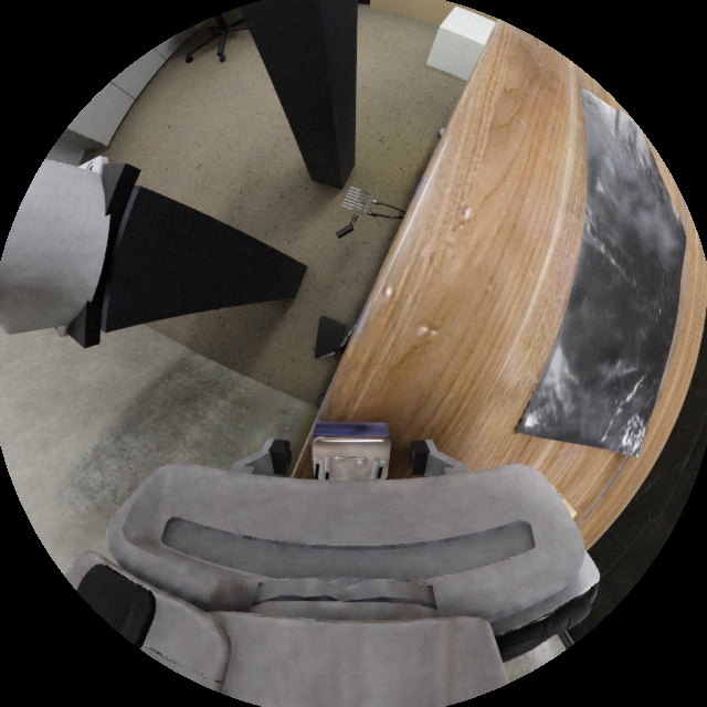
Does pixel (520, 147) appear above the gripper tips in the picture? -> yes
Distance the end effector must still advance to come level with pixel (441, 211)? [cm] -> about 1.7 cm
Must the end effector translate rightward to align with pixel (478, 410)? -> yes
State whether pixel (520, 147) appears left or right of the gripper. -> right
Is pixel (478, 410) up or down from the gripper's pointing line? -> up
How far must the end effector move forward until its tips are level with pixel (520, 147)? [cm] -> about 1.6 cm
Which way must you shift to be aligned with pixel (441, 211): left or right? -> right
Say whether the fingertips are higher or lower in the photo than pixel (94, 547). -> higher
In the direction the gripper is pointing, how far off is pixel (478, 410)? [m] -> about 0.018 m
